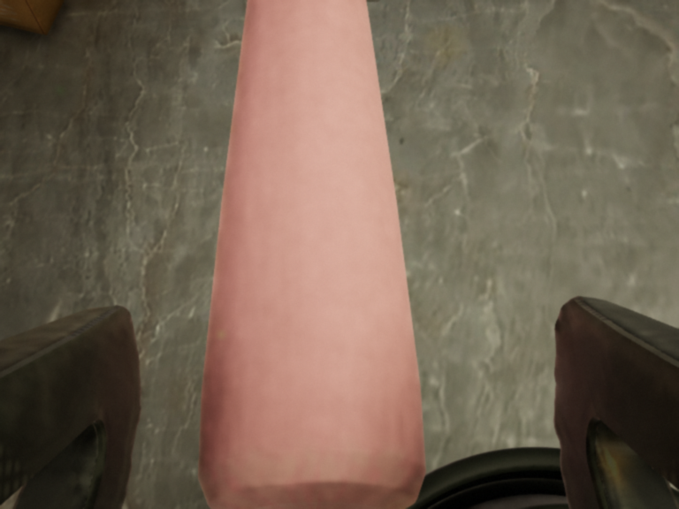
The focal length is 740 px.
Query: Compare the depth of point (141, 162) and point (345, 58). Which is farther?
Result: point (141, 162)
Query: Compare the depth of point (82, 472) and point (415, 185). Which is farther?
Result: point (415, 185)
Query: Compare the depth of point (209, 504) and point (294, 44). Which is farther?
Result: point (294, 44)
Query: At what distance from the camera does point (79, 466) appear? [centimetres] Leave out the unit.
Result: 7.5
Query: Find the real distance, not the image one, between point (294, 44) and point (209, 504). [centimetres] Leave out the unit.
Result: 6.2
